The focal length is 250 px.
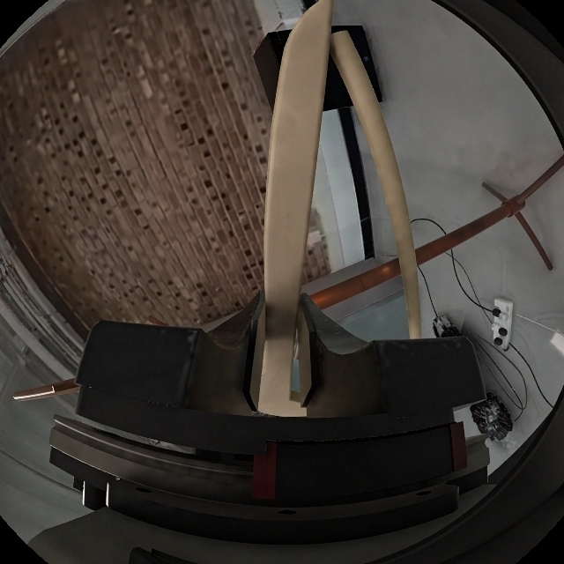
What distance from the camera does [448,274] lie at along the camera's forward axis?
1.08 meters

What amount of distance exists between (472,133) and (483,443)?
1008 mm

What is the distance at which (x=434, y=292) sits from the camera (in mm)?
1262

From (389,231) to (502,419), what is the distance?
130.7 cm

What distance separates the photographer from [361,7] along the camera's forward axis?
611 mm

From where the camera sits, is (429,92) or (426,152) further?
(426,152)

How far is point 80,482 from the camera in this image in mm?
27

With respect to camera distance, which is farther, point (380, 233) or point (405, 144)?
point (380, 233)

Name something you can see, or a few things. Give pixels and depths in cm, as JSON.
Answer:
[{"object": "white power strip", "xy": [502, 305], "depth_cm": 73.0}, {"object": "brown wooden coat stand", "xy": [463, 235], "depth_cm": 43.2}]

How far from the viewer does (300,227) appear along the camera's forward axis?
93 millimetres

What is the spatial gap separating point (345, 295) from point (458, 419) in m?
1.71

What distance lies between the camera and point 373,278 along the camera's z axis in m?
0.42

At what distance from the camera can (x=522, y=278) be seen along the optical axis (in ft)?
2.04

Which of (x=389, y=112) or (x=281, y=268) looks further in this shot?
(x=389, y=112)

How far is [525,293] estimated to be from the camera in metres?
0.62

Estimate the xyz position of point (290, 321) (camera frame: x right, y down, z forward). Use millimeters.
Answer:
(4, 20, 129)

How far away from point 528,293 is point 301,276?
1.02 m

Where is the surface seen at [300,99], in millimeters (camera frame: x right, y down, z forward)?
(5, -55, 61)
